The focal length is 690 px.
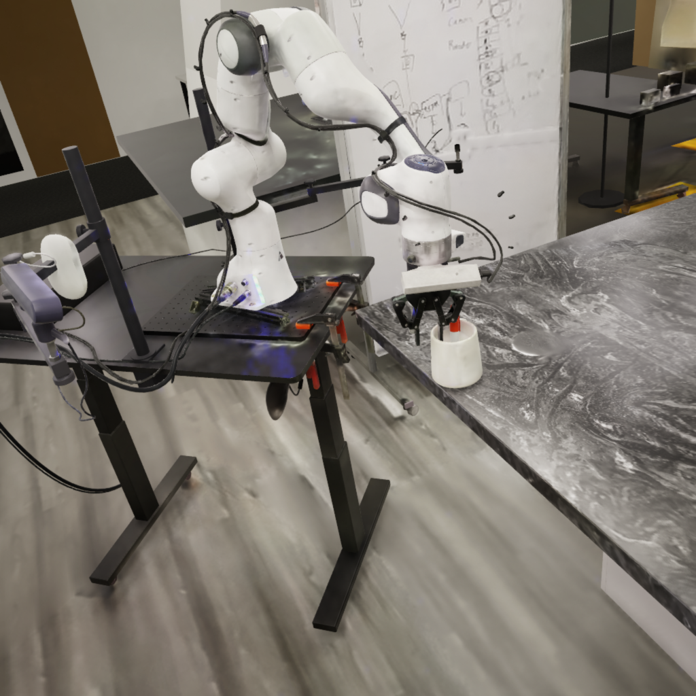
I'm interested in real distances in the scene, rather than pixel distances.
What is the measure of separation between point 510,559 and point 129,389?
4.285 feet

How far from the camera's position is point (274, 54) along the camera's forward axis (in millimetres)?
1257

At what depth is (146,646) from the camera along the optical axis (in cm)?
210.1

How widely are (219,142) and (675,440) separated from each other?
1160 millimetres

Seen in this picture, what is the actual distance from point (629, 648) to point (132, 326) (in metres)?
1.555

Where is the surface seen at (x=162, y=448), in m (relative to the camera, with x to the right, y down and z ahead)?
(-0.795, 0.430, 2.945)

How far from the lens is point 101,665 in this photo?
2065 millimetres

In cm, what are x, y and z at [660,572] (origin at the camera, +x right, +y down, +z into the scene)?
(41.8, 30.1, 91.9)

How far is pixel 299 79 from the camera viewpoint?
1224mm

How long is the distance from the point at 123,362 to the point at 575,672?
142.4cm

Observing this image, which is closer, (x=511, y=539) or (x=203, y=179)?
(x=203, y=179)

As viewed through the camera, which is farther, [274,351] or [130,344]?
[130,344]

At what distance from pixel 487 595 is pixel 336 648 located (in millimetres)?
477

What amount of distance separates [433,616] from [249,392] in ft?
4.911

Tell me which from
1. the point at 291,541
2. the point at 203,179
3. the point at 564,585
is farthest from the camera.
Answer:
the point at 291,541

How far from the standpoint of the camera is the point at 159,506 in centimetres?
250.5

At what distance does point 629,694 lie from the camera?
5.757 feet

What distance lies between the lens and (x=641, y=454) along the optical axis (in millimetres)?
1112

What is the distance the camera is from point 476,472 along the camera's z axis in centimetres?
253.1

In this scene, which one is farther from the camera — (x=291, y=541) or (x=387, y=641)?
(x=291, y=541)

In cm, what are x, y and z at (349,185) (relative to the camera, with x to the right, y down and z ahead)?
(0.5, -47.8, 202.3)

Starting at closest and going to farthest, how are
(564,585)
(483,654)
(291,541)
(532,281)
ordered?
(532,281), (483,654), (564,585), (291,541)

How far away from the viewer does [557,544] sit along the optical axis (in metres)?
2.193
